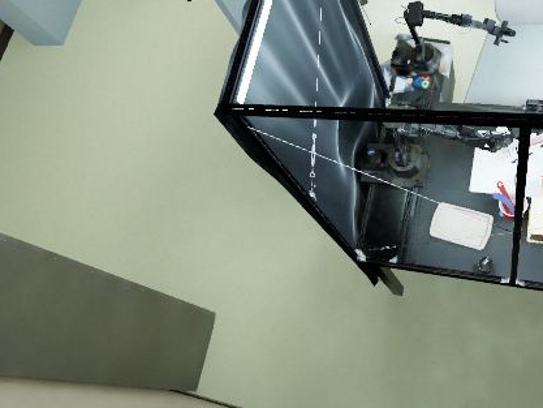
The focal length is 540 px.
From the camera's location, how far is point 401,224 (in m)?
2.251

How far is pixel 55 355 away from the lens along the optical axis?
2137 mm

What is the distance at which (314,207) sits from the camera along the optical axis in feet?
5.614

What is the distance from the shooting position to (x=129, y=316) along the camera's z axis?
8.256 feet

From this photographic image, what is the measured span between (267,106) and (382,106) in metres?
1.508

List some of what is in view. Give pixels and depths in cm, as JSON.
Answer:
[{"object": "tray", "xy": [462, 224], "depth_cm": 217.3}]

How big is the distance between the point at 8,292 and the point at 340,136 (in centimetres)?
135.4

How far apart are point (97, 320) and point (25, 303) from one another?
15.66 inches

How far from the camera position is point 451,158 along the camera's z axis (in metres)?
2.289

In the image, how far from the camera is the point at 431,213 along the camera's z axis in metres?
2.240

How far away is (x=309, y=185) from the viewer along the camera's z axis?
1712mm

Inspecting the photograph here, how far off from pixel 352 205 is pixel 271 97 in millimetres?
856

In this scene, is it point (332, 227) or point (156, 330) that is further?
point (156, 330)

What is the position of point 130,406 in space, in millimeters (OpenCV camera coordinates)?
(-538, 773, 2122)

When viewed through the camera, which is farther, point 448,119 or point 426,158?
point 426,158

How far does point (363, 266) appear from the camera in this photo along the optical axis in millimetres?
2474

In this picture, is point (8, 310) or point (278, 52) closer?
point (278, 52)

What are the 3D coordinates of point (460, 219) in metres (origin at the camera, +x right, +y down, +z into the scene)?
(0.764, 0.063, 2.184)
